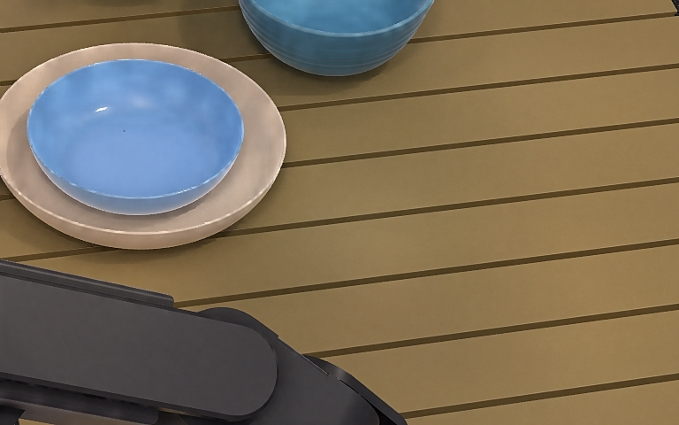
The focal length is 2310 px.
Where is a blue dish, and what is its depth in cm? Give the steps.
Position in the image: (189, 120)
Edges: (27, 137), (243, 137)
Span in pixels = 243 - 27 = 216 px
Real span ~ 13.4 cm
Depth = focal length * real span / span in pixels = 2310 * 13.4 / 216 = 143.3 cm
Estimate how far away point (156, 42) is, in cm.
154.5
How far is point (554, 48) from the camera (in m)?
1.57
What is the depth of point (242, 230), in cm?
141.6
